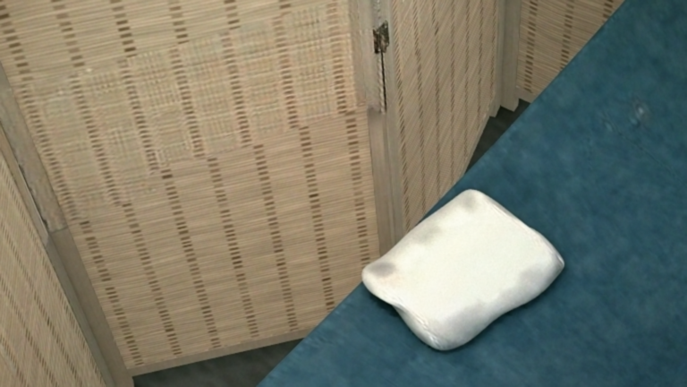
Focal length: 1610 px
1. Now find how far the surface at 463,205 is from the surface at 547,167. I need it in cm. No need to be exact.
That's roughly 14 centimeters.
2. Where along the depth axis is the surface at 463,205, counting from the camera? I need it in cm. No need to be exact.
That's 200 centimeters.
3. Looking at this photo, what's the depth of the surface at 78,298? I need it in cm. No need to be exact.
Approximately 246 centimeters.
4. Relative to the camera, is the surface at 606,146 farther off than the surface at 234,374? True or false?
False.
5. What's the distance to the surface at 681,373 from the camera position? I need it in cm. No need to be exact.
Roughly 190 centimeters.
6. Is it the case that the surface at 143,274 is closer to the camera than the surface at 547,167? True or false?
False.
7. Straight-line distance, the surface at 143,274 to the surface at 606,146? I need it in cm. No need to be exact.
That's roughly 77 centimeters.
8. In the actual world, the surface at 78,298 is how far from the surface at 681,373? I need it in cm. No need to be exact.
99 centimeters
